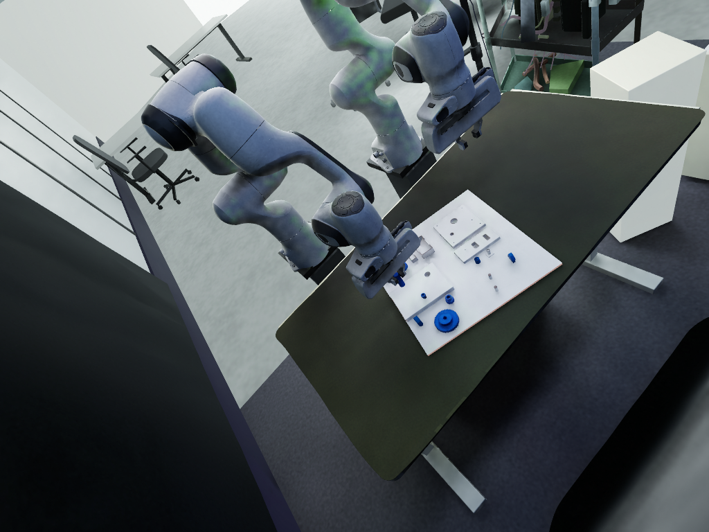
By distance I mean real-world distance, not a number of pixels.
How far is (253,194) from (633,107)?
1.086 metres

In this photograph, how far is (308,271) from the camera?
1264 millimetres

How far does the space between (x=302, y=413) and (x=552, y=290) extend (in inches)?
60.35

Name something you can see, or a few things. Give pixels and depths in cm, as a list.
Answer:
- white task board (442, 262): 103.1 cm
- blue round disc (446, 324): 90.2 cm

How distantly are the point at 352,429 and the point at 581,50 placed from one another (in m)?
2.060

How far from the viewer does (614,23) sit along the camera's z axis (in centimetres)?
184.5

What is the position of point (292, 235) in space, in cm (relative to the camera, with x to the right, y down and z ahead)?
(-19.7, -9.6, 117.3)

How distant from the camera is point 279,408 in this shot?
2069mm

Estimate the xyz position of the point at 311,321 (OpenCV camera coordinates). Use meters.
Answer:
(-0.133, 0.172, 1.154)

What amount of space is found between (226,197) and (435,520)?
141.1cm

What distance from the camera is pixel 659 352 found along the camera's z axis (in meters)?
1.385

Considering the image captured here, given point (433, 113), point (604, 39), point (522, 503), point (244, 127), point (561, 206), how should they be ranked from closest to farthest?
point (244, 127) < point (433, 113) < point (561, 206) < point (522, 503) < point (604, 39)

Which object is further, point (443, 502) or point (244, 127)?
point (443, 502)

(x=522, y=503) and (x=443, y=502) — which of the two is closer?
(x=522, y=503)

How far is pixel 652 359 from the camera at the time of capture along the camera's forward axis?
138.5 centimetres

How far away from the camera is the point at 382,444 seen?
32.99 inches

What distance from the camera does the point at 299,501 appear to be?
1.723 metres

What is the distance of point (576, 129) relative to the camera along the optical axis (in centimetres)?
107.7
